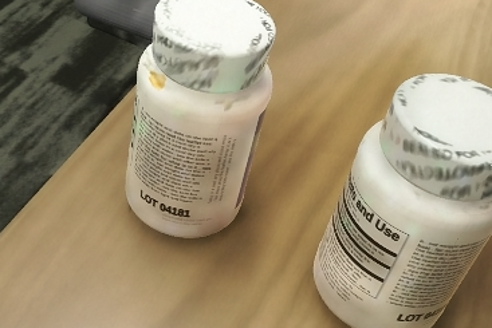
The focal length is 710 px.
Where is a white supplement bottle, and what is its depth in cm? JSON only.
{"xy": [388, 252], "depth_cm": 21.4}
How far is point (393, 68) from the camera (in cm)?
36.3
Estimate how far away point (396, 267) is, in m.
0.22
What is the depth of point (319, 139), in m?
0.32
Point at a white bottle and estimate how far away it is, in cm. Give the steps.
Position in the image: (174, 162)
Opposite edges: (131, 133), (253, 156)
Size in pixels = √((253 - 131)² + (156 - 133)²) = 124 px
Physical size ≈ 4.3 cm
Distance = focal length × physical size / size in pixels = 710 × 4.3 / 124 = 24.6 cm
